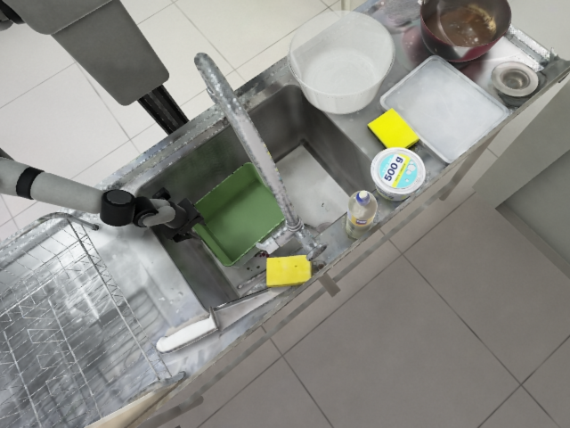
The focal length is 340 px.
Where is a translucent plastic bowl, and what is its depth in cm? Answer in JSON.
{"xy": [328, 54], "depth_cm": 100.4}
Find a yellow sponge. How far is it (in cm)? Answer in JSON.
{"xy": [298, 266], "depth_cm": 79.9}
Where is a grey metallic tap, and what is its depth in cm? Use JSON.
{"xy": [272, 178], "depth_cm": 35.9}
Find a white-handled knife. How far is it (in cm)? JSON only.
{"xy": [238, 308], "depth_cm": 79.1}
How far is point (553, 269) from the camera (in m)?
1.654
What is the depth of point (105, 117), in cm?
208.4
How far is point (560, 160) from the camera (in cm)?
125.4
